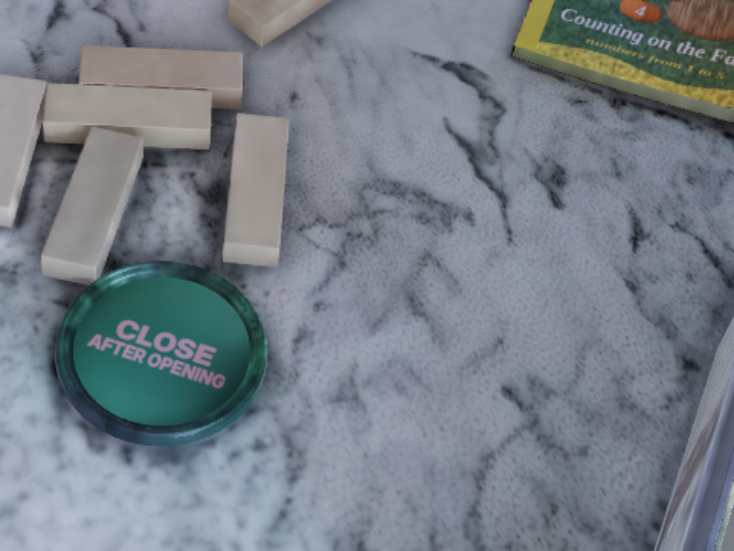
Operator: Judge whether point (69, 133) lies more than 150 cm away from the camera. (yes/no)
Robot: no
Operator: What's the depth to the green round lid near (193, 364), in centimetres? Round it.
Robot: 61 cm
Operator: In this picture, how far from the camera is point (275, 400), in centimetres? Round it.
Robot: 61 cm
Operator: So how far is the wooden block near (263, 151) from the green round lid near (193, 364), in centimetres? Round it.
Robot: 11 cm
